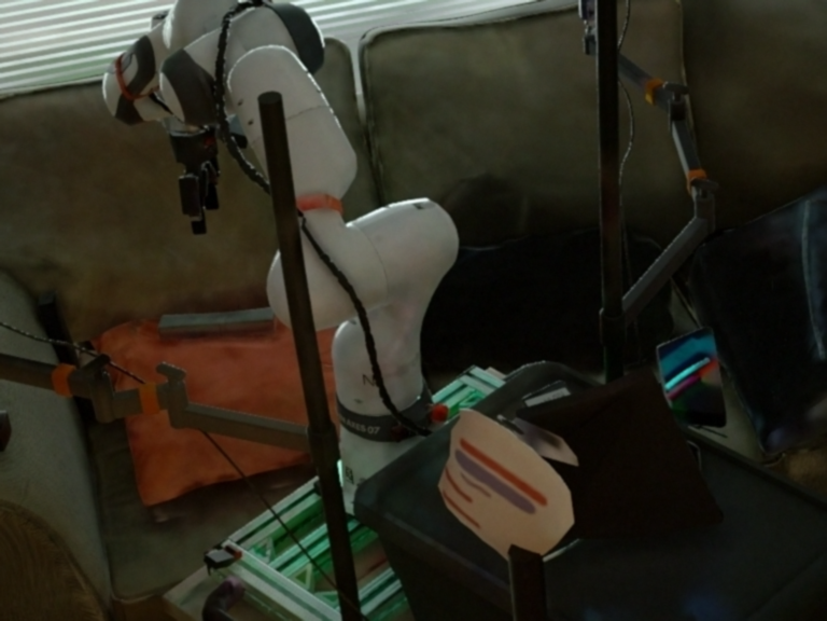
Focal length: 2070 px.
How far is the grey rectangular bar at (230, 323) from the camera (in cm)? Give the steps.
Real span: about 19.3 cm
Opposite edges: (158, 328), (276, 320)
Span in the image = sqrt((276 - 158)^2 + (328 - 320)^2) = 118 px
Distance = focal length * real span / span in the image = 2070 * 19.3 / 118 = 338.6 cm
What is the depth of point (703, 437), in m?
2.499
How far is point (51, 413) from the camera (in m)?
3.214
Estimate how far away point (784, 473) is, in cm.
326.1
